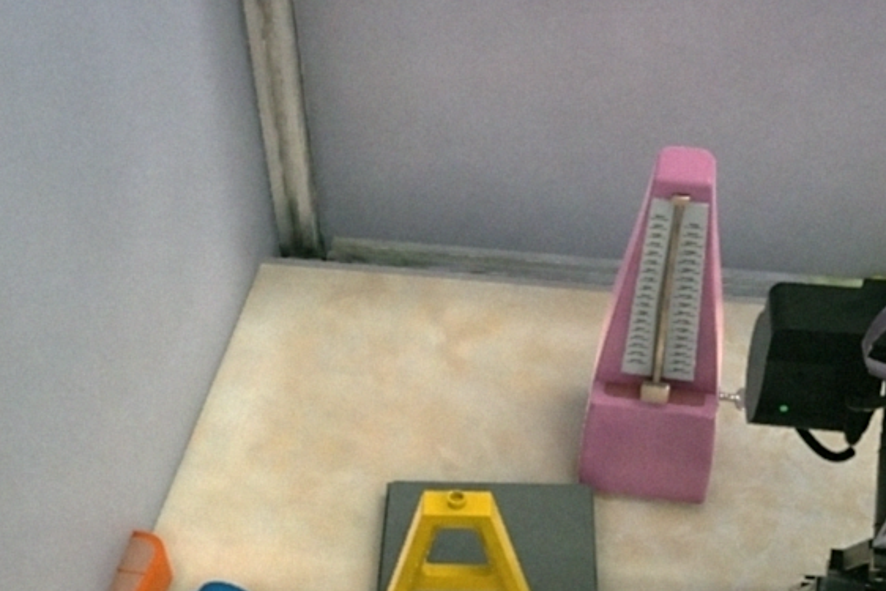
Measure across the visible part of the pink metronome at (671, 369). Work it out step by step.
True span ≈ 21.2 cm
Opposite edges: (649, 497), (710, 153)
Span in the image = √((710 - 649)² + (497 - 153)²) = 349 px
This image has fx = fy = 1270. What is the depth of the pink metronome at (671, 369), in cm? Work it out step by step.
Depth = focal length × true span / span in the image = 1270 × 21.2 / 349 = 77.1 cm
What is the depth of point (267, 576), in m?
0.748
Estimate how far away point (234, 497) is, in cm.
79.0
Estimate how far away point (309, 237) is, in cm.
97.5
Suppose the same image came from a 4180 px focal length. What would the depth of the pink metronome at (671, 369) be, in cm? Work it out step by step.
Depth = focal length × true span / span in the image = 4180 × 21.2 / 349 = 253.9 cm
